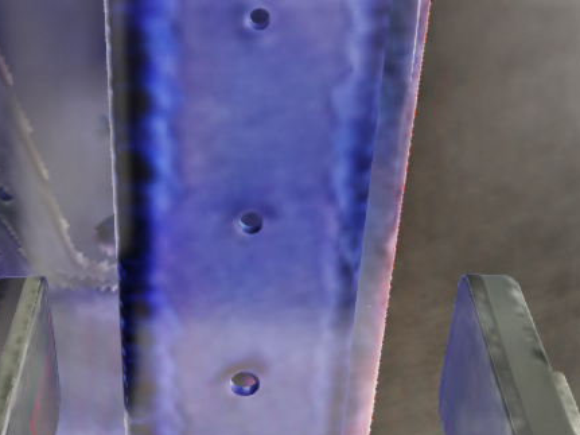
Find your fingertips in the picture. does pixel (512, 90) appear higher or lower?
higher

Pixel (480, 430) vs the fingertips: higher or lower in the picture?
lower

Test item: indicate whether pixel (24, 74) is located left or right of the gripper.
left

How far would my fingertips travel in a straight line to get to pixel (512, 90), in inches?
3.3

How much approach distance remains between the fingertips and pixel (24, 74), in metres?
0.066

